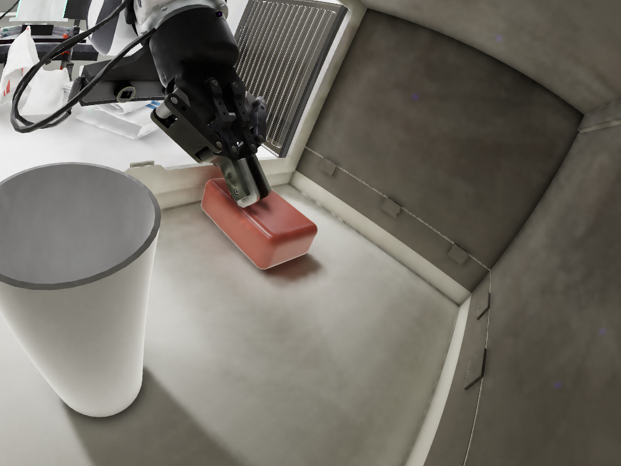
Seen from the camera, point column 334, row 348 lies at a depth of 7.9 inches.
The Euclidean distance from the cup located at column 73, row 333 to the red block located at column 247, row 228 measures 6.9 inches.
Point column 334, row 348 and point column 120, row 433 are 5.9 inches apart.
Point column 463, row 393 is at a depth of 5.8 inches.
